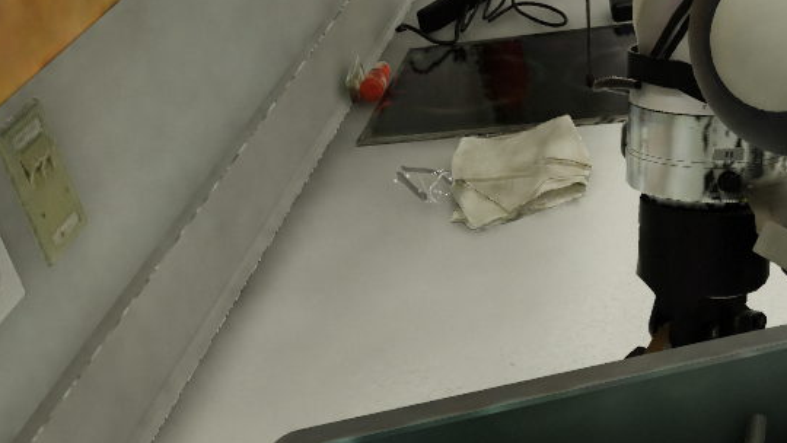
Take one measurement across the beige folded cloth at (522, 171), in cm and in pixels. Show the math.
Real span ≈ 15.1 cm
Endpoints: (452, 187), (590, 157)
Apparent span = √((590 - 452)² + (187 - 157)²) = 141 px
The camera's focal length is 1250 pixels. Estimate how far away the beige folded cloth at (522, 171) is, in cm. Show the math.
Depth = focal length · real span / apparent span = 1250 · 15.1 / 141 = 133.9 cm
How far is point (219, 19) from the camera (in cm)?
130.4
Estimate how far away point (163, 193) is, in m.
1.167
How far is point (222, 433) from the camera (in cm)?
105.5
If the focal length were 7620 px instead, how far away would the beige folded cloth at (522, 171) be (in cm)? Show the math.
Depth = focal length · real span / apparent span = 7620 · 15.1 / 141 = 816.0 cm
